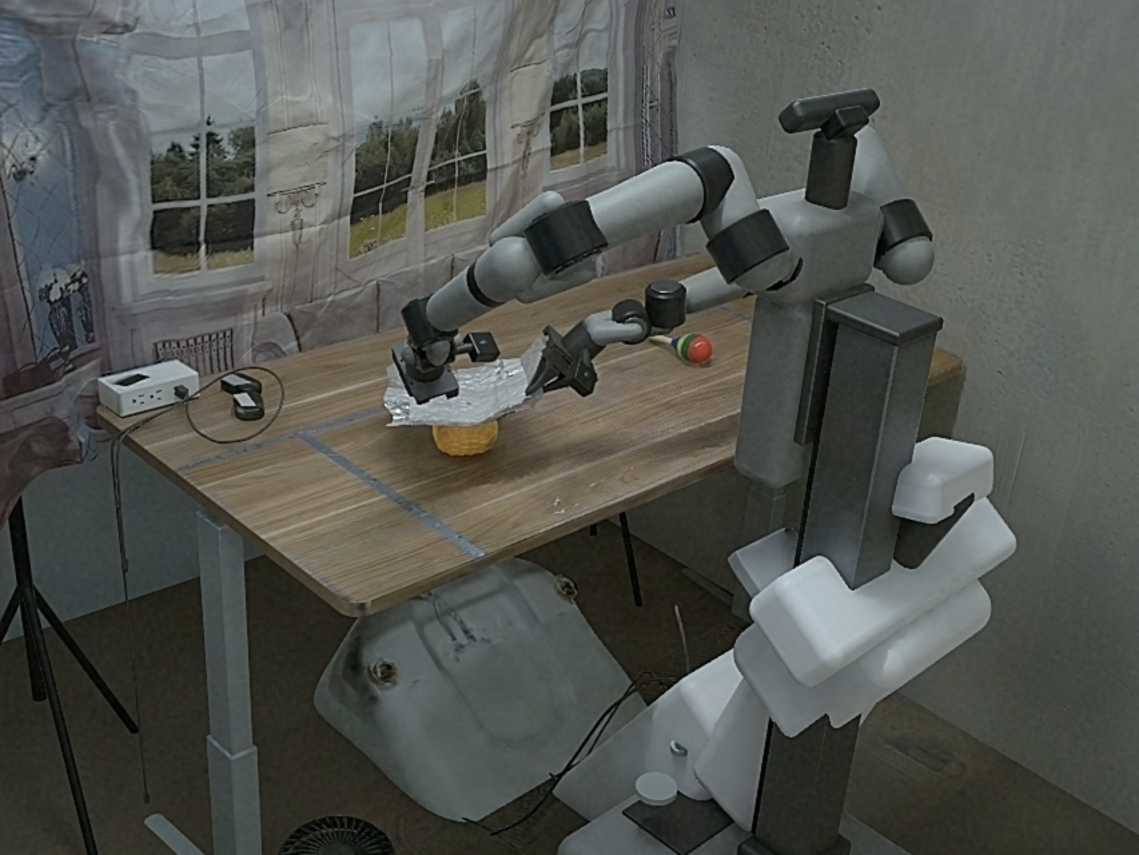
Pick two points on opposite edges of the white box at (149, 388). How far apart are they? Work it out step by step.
True span ≈ 15.6 cm
Opposite edges: (100, 400), (198, 377)
Span in pixels = √((198 - 100)² + (400 - 377)²) = 101 px
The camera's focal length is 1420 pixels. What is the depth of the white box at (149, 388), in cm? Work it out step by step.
Depth = focal length · true span / span in pixels = 1420 · 15.6 / 101 = 219.3 cm
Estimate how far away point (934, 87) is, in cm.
275.6
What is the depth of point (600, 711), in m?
3.04
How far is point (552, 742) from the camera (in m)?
2.94
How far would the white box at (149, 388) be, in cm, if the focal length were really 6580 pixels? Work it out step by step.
Depth = focal length · true span / span in pixels = 6580 · 15.6 / 101 = 1016.3 cm
